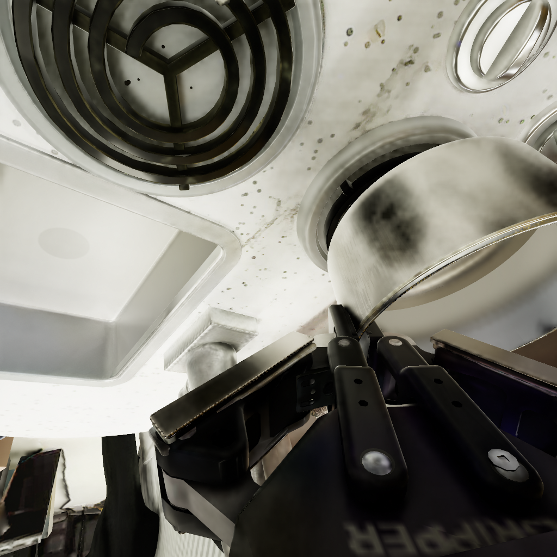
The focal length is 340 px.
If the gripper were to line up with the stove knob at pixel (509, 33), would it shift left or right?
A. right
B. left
A
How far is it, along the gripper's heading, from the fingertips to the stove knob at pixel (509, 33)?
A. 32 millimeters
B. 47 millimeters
A
